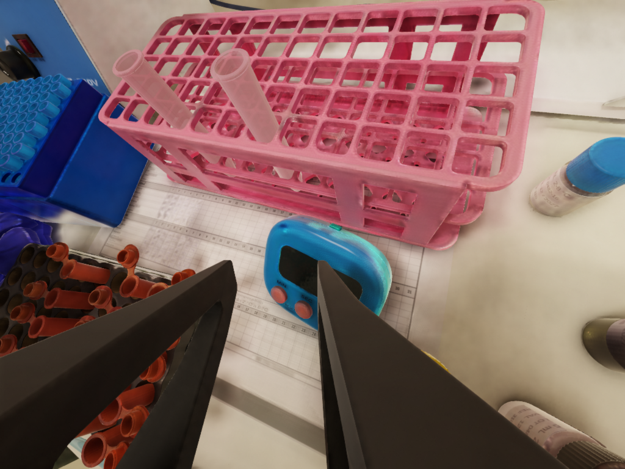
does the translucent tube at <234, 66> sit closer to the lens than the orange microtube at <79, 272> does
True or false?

true

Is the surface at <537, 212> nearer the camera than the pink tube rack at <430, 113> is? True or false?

true

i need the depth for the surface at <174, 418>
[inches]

2.3 inches

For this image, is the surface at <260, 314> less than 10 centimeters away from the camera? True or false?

false

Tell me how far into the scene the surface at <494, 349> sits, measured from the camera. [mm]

122 millimeters

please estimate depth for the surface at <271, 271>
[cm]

13.5 centimeters

